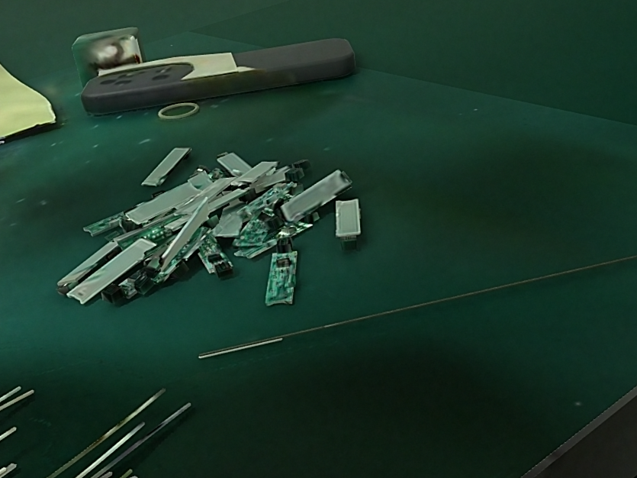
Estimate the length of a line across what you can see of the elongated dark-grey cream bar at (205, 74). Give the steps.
Real span ≈ 15.6 cm
Edge pixels: (80, 94), (353, 52)
Apparent span = √((353 − 80)² + (94 − 52)²) = 276 px
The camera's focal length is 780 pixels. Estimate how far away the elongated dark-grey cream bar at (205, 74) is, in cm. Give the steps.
Depth = focal length × real span / apparent span = 780 × 15.6 / 276 = 44.1 cm
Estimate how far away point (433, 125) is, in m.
0.354
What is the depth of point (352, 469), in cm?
17.8
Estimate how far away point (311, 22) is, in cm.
56.0
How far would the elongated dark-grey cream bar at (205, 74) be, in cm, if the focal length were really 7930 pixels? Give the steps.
Depth = focal length × real span / apparent span = 7930 × 15.6 / 276 = 448.2 cm
